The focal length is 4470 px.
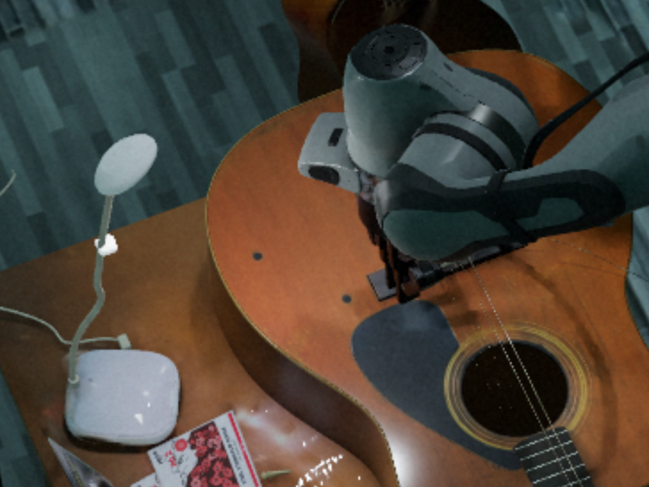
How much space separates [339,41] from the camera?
4.790 m

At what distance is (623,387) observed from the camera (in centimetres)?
423.8

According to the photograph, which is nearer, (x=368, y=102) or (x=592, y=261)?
(x=368, y=102)

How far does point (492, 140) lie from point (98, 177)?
0.360 meters

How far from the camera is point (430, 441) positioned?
4203mm

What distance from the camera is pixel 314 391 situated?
4.265 m

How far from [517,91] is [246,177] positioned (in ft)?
1.460

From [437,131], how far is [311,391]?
16.78 inches

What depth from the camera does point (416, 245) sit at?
3.921 meters

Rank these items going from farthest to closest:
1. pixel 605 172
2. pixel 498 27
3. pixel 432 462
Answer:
pixel 498 27 → pixel 432 462 → pixel 605 172

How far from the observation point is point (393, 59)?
12.946 feet

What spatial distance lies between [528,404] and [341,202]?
0.878 feet

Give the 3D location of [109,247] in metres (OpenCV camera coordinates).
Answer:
(-0.195, 0.003, 4.052)

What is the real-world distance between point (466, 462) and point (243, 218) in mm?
335

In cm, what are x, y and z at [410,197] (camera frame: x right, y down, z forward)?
(7.5, -4.0, 389.9)

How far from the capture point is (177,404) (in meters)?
4.331

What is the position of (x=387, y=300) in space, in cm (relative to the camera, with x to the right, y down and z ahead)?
(6.1, 5.5, 427.6)

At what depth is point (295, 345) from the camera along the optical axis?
4249 millimetres

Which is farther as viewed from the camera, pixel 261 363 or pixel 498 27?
pixel 498 27

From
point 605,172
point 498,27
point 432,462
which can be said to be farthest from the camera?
point 498,27

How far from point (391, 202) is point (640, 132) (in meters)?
0.255

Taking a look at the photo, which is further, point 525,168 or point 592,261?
point 592,261

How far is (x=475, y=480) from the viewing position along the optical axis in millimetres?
4184
